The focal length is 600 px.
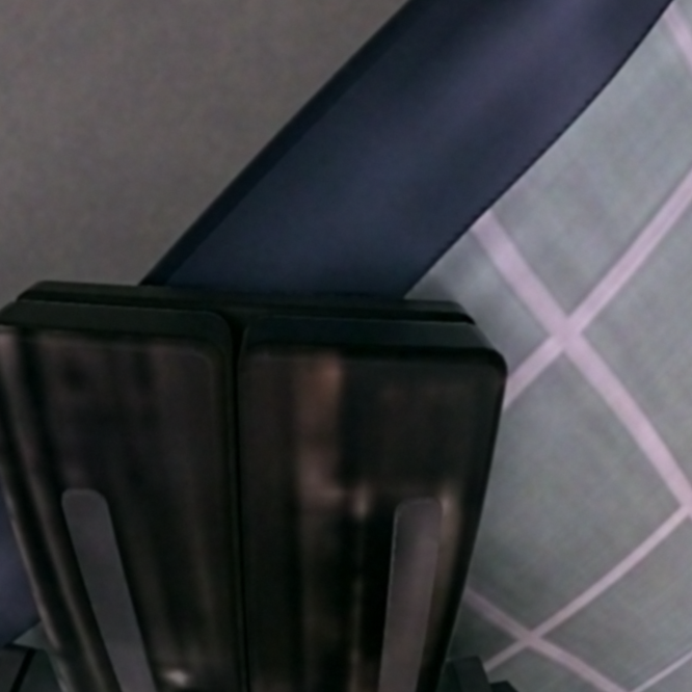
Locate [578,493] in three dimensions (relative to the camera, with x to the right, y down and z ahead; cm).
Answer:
(3.8, 2.5, 9.3)

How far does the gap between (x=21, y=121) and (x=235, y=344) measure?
0.823 meters

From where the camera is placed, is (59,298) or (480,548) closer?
(59,298)

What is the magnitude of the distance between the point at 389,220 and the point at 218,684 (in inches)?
2.78

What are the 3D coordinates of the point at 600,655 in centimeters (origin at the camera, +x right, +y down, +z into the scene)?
(5.5, 6.8, 11.2)

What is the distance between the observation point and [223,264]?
2.95 inches

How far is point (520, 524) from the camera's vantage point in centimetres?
9.3

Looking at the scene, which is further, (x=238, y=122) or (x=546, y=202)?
(x=238, y=122)

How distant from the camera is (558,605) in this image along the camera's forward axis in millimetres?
103

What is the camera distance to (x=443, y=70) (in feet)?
0.222

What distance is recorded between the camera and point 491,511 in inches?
3.60

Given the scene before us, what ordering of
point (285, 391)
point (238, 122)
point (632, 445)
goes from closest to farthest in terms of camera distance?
point (285, 391) < point (632, 445) < point (238, 122)

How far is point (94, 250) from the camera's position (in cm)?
78.6

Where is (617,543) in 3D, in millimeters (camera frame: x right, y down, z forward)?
(49, 37, 99)

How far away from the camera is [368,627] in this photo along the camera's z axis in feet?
0.249

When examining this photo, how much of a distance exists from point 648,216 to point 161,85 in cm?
76.3

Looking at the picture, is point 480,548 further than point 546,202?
Yes

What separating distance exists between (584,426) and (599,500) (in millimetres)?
16

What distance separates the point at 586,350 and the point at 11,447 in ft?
0.252

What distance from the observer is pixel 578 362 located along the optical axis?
84mm

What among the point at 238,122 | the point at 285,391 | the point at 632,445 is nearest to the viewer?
the point at 285,391

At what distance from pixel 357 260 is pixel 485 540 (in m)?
0.051

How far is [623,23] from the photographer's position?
0.067 metres
